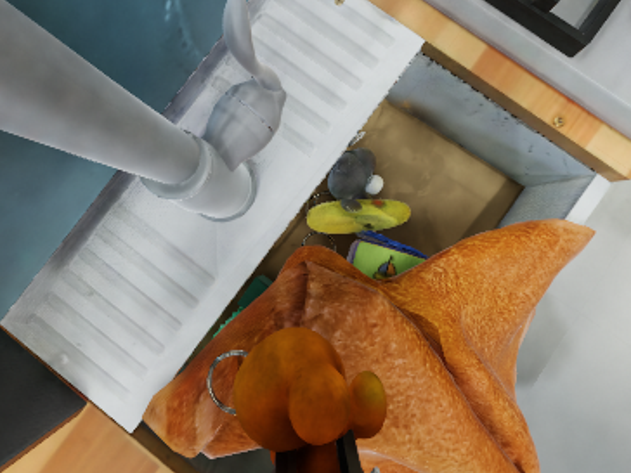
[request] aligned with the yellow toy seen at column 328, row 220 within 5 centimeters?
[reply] No.
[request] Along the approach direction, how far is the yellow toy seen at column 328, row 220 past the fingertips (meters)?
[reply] Looks like 0.128 meters.
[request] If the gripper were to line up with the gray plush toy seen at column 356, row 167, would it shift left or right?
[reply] For the gray plush toy seen at column 356, row 167, it's right.
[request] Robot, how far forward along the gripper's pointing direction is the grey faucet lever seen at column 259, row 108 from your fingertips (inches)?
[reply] About 1.1 inches.
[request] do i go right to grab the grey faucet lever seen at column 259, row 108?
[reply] No.
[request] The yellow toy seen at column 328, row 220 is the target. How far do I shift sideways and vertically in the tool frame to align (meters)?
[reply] To center the yellow toy seen at column 328, row 220 on the tool axis, the gripper moves 0.019 meters right and 0.082 meters up.
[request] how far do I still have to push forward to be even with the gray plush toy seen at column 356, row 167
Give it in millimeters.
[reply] About 130 millimeters, forward only.
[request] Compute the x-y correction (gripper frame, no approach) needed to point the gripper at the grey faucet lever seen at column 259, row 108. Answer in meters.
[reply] The alignment correction needed for the grey faucet lever seen at column 259, row 108 in the gripper's frame is 0.024 meters left and 0.141 meters up.
